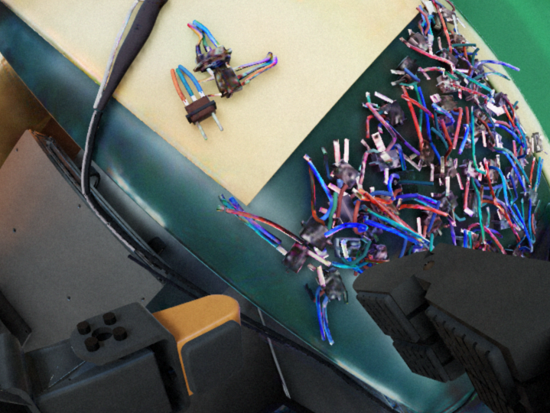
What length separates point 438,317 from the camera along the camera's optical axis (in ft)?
0.180

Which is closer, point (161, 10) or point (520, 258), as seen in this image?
point (520, 258)

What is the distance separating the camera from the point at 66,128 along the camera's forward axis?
0.213m

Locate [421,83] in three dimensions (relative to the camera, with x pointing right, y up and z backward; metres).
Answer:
(0.148, 0.124, -0.255)

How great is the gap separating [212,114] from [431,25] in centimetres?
25.9

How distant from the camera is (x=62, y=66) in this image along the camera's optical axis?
0.208 metres

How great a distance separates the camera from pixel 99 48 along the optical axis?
0.689ft

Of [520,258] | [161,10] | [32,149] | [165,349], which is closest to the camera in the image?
[520,258]

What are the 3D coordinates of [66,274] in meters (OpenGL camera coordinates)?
(-0.492, -0.162, -0.564)

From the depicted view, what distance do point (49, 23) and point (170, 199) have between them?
0.784 feet

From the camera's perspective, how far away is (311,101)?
23.7 centimetres

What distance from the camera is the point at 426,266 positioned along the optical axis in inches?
2.89

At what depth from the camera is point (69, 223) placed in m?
0.564

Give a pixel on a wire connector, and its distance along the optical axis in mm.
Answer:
(231,79), 214 mm

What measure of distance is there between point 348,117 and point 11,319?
2.953ft

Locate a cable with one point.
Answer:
(84, 179)

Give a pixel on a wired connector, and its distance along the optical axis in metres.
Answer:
(493,110), 0.247 metres

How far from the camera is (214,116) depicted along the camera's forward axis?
8.56 inches

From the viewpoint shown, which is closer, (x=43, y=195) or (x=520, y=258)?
(x=520, y=258)

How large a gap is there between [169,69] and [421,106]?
0.716ft
